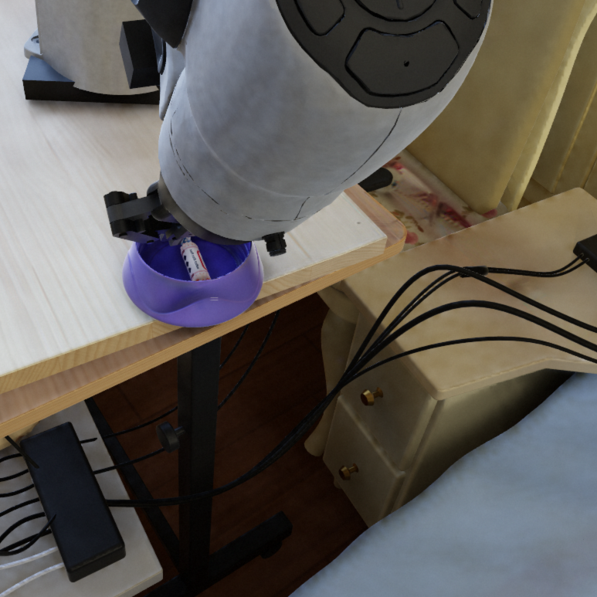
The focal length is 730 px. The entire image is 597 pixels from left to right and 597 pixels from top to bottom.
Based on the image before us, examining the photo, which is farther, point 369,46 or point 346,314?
point 346,314

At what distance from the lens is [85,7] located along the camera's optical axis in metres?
0.618

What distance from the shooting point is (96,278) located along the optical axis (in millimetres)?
531

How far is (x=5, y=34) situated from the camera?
0.753 meters

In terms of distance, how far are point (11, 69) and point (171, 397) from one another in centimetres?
72.2

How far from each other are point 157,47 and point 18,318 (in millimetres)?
238

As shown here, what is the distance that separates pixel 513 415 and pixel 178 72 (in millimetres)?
794

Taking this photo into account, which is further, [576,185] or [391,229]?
[576,185]

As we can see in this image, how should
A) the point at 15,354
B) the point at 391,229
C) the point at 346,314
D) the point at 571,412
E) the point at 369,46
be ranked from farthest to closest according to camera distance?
1. the point at 346,314
2. the point at 571,412
3. the point at 391,229
4. the point at 15,354
5. the point at 369,46

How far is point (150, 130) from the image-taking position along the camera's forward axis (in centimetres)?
66.4

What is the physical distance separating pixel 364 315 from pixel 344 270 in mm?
274

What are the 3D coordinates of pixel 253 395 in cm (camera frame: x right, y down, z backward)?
(-8.1, 17.4, -132.7)

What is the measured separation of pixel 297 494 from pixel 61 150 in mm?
758

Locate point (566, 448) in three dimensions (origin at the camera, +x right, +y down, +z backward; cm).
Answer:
(28.0, 15.6, -78.5)

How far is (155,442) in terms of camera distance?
1.238 m

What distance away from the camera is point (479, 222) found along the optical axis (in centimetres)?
102.0

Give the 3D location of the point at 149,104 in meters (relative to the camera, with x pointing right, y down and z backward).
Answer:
(-0.144, -0.187, -0.692)

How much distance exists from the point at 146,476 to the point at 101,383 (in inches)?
29.25

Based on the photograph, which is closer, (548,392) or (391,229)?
(391,229)

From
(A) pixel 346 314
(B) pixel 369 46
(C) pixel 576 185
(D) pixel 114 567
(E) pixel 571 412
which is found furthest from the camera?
(C) pixel 576 185

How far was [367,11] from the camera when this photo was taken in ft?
0.640

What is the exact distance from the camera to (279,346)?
1410 mm

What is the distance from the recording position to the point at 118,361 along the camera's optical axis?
505 mm
